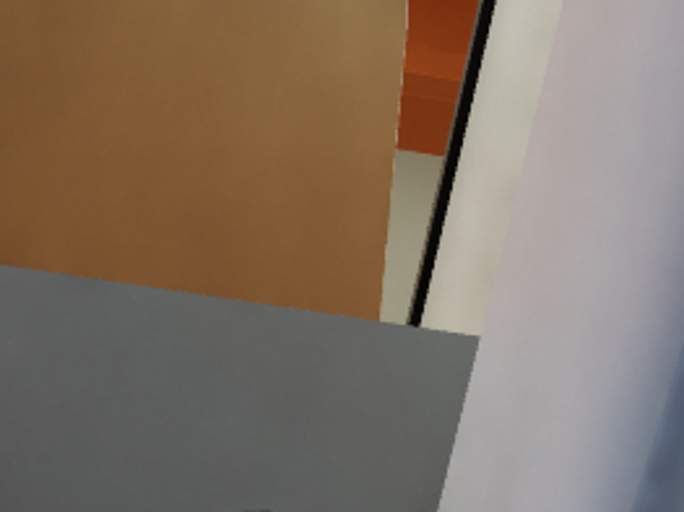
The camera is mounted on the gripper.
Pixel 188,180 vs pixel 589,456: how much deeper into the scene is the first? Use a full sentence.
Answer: The front-to-back separation from pixel 589,456 back to pixel 188,180 is 70.9 centimeters.
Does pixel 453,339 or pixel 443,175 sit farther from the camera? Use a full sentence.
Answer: Depth comparison of pixel 453,339 and pixel 443,175: the farther is pixel 443,175.
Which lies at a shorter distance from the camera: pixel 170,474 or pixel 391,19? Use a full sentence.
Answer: Measured from the camera, the closer of pixel 170,474 and pixel 391,19 is pixel 170,474.
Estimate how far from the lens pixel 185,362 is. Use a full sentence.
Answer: The z-distance from the camera to pixel 185,362 is 47.8 centimeters.
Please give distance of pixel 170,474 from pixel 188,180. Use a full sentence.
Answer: Pixel 188,180 lies at a distance from pixel 170,474 of about 52.6 centimeters.
